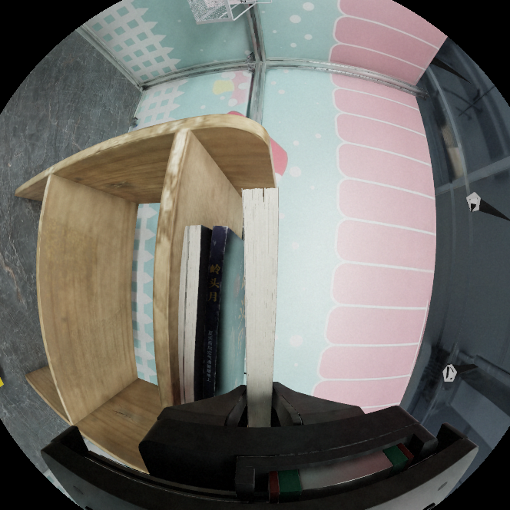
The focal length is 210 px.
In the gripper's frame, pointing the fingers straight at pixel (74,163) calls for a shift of 8 inches to the left and 8 inches up.
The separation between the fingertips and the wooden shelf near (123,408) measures 13 inches.
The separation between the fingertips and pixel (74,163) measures 11 inches.
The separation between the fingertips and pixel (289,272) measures 15 inches.
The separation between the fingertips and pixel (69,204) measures 13 inches.
